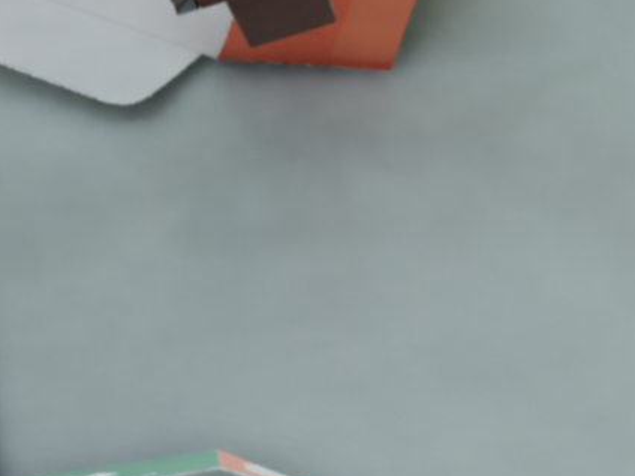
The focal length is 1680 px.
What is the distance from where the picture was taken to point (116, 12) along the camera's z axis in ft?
1.489

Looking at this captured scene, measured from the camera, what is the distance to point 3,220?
413 mm

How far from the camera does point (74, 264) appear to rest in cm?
40.4

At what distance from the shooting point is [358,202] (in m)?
0.421

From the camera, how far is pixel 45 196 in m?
0.419

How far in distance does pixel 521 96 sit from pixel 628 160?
3.6cm

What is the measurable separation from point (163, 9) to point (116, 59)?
2.7 cm

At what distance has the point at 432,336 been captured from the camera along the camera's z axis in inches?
15.40

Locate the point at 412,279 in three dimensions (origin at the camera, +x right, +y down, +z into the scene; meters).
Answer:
(0.023, 0.010, 0.403)

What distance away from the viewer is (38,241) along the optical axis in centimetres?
40.8

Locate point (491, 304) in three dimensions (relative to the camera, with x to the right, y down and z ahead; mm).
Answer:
(42, 16, 398)

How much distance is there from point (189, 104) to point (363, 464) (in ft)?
0.408

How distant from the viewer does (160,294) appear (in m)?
0.398

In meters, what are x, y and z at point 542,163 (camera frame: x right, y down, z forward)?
(0.059, -0.019, 0.433)

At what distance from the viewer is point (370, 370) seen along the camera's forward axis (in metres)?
0.383
